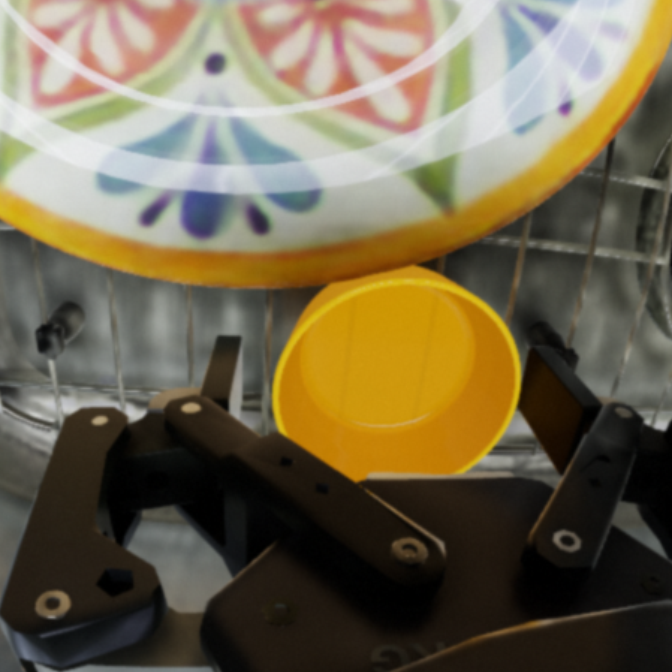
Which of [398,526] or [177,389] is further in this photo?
[177,389]

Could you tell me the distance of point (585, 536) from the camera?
3.11 inches

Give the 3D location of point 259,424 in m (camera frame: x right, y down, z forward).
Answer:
(-0.031, 0.036, 0.223)

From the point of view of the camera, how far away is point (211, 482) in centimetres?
11.6

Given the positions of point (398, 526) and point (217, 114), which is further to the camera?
point (217, 114)

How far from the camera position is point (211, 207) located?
0.147m

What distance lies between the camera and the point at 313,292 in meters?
0.205

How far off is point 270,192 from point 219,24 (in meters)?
0.049

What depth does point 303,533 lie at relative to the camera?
8.3 centimetres

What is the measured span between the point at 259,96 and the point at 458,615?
131 mm

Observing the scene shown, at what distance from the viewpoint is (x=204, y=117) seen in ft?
0.467

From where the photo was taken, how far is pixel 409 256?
0.509 ft

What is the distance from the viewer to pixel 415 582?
2.77 inches

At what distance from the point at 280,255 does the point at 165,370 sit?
8.7cm

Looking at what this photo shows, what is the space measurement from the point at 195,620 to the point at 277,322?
143 mm

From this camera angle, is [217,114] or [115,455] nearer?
[115,455]

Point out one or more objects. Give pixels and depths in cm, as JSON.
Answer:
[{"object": "sink grid", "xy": [538, 337], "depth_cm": 20.7}]

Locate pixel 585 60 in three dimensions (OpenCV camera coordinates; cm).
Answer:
(7.2, -7.6, 13.4)
